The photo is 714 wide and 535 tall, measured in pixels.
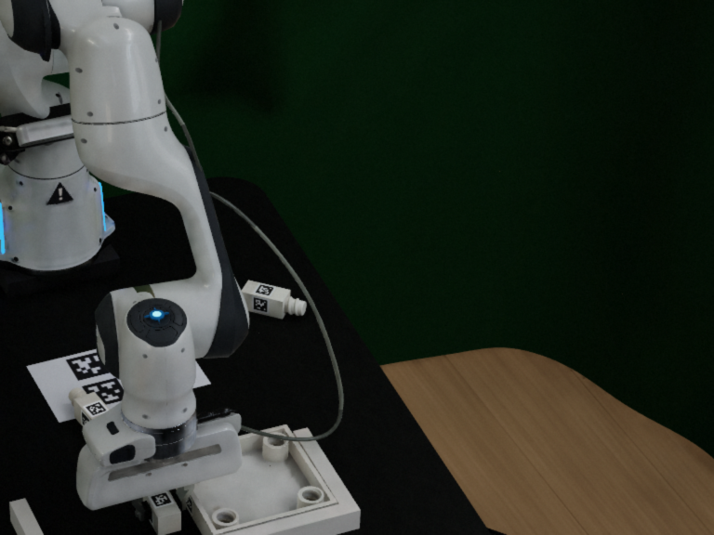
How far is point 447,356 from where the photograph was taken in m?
4.533

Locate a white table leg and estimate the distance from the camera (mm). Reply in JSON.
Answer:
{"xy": [274, 297], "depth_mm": 3363}

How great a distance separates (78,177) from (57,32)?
498 millimetres

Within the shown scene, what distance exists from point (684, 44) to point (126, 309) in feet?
4.531

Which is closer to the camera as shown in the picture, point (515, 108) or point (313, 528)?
point (313, 528)

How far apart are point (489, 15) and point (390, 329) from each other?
0.632 metres

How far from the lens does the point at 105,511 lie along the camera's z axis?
3.039 m

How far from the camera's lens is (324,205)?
421.8cm

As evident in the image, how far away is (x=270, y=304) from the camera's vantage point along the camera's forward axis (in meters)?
3.366

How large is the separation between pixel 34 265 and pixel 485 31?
3.589 feet

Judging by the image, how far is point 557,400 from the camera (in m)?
4.438

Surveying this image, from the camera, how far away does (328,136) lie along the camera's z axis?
413.8 centimetres

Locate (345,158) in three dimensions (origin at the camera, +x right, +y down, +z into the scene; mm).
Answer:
(-20, -184, 4178)

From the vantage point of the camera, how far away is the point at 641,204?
419.1 centimetres

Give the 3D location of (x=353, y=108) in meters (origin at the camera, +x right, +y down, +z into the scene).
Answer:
(-0.005, -0.265, 4.129)

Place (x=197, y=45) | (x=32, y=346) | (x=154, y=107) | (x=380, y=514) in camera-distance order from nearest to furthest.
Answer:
(x=154, y=107), (x=380, y=514), (x=32, y=346), (x=197, y=45)

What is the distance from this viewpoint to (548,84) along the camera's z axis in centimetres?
421.8

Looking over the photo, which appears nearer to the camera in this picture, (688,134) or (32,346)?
(32,346)
